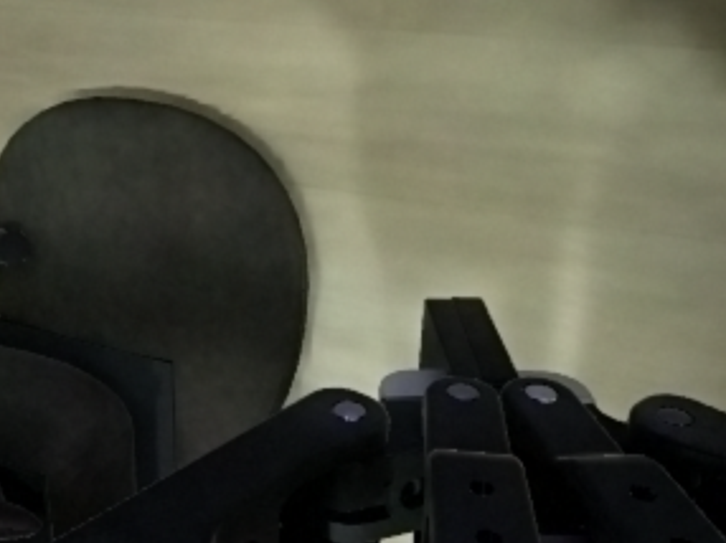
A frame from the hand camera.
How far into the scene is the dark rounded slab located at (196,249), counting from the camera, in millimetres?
Approx. 1149 mm.
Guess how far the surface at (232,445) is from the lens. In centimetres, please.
Approx. 10.7 cm.
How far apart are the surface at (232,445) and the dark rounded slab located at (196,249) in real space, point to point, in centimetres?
Approx. 106.9 cm.
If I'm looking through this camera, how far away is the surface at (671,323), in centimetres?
Approx. 108.4 cm.
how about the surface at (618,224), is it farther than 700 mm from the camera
Yep.
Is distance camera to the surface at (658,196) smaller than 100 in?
Yep.
